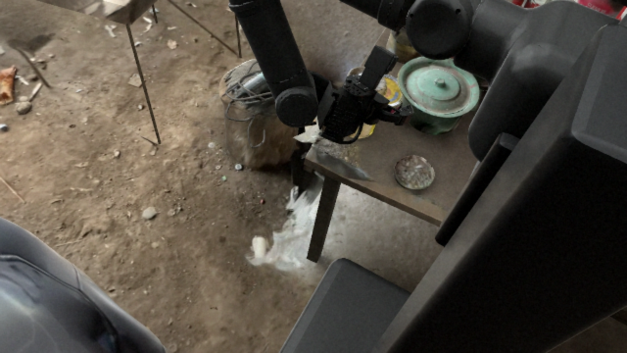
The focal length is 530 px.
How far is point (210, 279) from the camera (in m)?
1.823
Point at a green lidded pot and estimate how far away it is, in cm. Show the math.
Position in the image: (447, 125)
Edge pixels: (402, 96), (479, 96)
Apparent size = 479 − 402 = 77 px
Real size ≈ 20.0 cm
Distance = focal length × real size / apparent size = 530 × 20.0 / 77 = 137.7 cm
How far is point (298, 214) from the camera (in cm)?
200.0
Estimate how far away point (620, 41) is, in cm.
45.5
